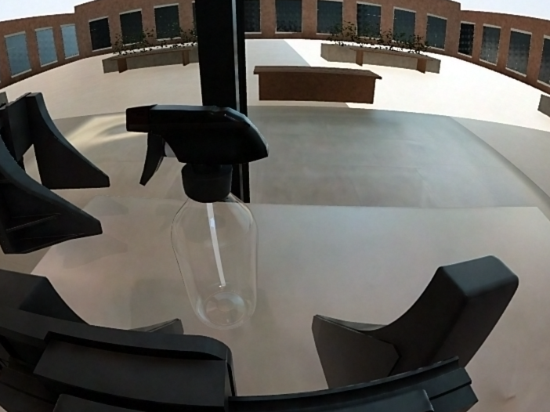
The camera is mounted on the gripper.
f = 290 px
The range from the camera to the clear spray bottle near <213, 230> is 176 millimeters.
Width-wise, the clear spray bottle near <213, 230> comes in at 57 millimeters.
